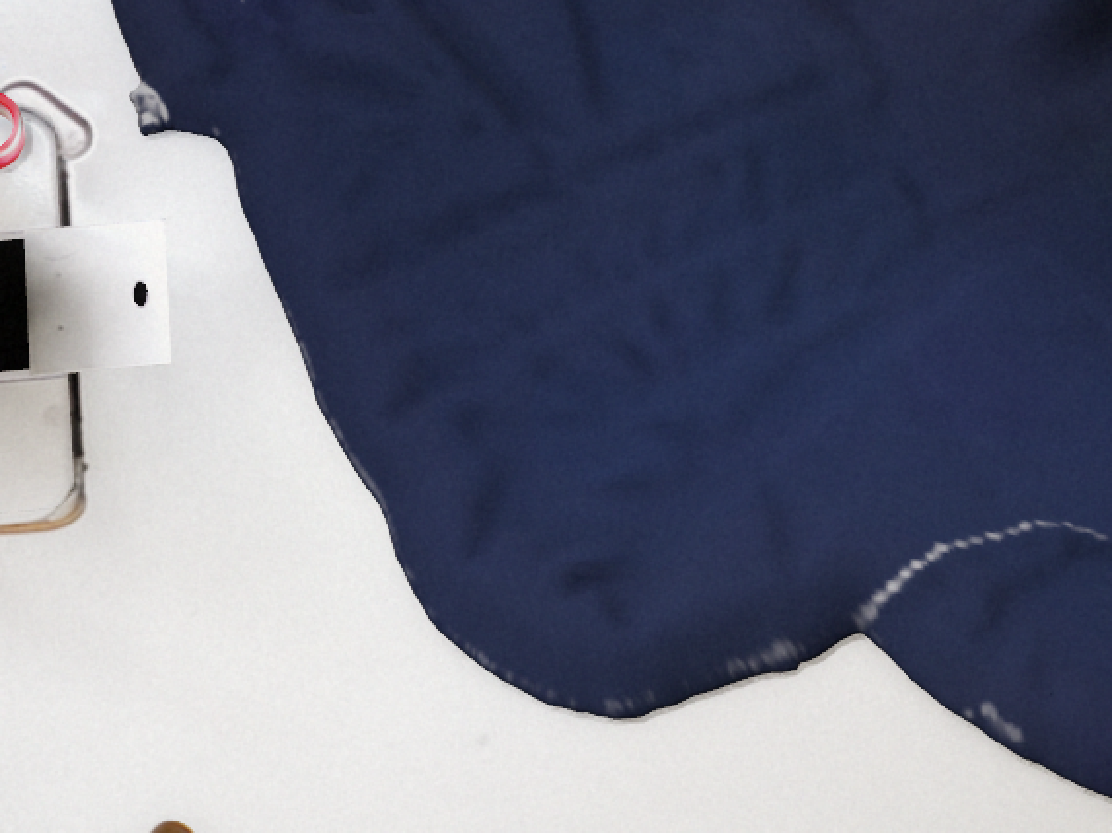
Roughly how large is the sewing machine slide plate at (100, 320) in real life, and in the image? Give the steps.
Actual span ≈ 5.3 cm
Edges: (27, 300), (167, 293)
Apparent span = √((167 − 27)² + (300 − 293)²) = 140 px
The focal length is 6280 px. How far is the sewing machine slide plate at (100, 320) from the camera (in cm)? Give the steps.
Depth = focal length × actual span / apparent span = 6280 × 5.3 / 140 = 237.7 cm
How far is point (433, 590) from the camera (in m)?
2.321
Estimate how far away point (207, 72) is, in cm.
241.6
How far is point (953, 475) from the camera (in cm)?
234.1
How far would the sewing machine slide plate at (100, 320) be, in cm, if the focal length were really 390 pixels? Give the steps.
Depth = focal length × actual span / apparent span = 390 × 5.3 / 140 = 14.8 cm
